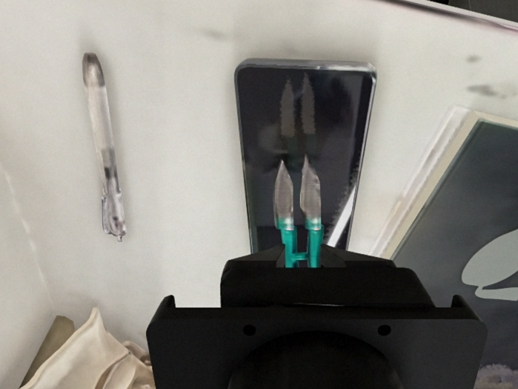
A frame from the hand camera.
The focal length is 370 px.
Break down the path from the hand to the clear pen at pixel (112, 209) into its three gripper-frame parts. No need to be exact. Don't use digits.
=> Left by thirteen centimetres, then up by one centimetre, then forward by six centimetres
